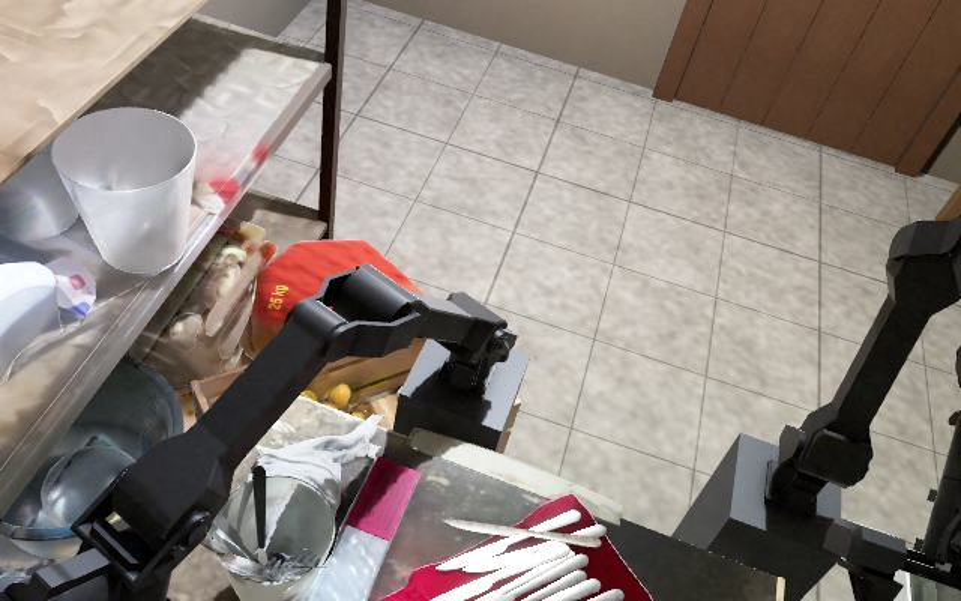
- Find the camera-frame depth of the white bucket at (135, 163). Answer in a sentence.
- The white bucket at (135, 163) lies at roughly 133.0 cm from the camera.
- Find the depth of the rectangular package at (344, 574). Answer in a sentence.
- The rectangular package at (344, 574) lies at roughly 90.5 cm from the camera.
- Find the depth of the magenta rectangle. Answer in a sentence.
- The magenta rectangle lies at roughly 95.8 cm from the camera.
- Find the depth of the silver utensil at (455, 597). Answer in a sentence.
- The silver utensil at (455, 597) lies at roughly 91.5 cm from the camera.
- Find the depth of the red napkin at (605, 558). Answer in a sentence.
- The red napkin at (605, 558) lies at roughly 98.6 cm from the camera.
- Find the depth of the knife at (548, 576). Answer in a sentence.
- The knife at (548, 576) lies at roughly 95.1 cm from the camera.
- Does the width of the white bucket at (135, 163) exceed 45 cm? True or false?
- false
